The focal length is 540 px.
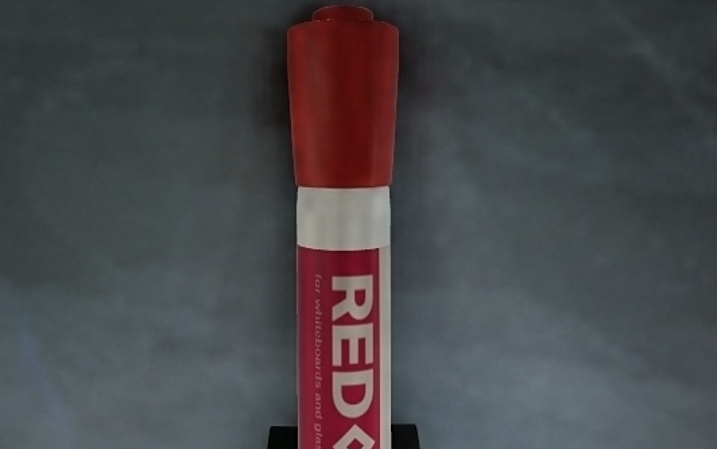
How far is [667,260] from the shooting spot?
0.361ft

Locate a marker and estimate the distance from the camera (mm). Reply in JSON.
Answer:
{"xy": [336, 225], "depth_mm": 85}

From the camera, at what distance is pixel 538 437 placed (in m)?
0.130

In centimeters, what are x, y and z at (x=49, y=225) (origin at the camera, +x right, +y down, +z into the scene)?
(-6.0, 0.0, 10.1)

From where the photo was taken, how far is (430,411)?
4.94 inches

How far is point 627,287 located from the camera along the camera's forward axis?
0.369 feet

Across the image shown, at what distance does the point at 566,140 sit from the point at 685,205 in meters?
0.028

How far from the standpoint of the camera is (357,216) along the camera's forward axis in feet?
0.279

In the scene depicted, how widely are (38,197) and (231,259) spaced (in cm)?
3.8

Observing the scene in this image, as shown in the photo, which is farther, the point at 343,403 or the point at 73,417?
the point at 73,417

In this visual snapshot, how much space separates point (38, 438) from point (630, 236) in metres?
0.136

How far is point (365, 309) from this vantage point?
0.287ft

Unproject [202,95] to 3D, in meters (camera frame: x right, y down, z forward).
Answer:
(-0.027, -0.023, 0.093)

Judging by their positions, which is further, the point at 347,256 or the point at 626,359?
the point at 626,359

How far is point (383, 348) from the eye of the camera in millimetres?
91

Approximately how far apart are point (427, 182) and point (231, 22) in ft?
0.148

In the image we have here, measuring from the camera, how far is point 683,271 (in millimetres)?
111
